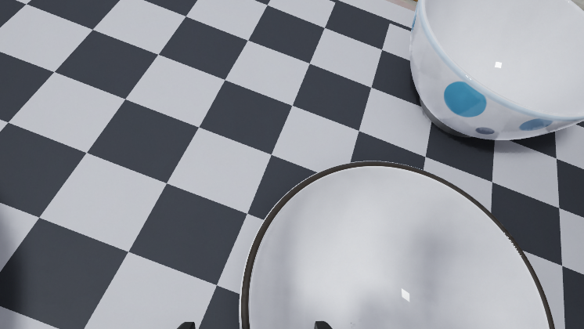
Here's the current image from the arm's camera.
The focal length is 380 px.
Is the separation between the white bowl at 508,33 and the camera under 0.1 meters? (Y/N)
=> N
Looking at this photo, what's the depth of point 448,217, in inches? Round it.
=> 6 inches
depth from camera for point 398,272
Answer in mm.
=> 182 millimeters
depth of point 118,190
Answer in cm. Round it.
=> 19 centimeters
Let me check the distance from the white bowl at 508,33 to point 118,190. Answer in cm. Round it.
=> 26 centimeters
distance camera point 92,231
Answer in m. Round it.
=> 0.18 meters
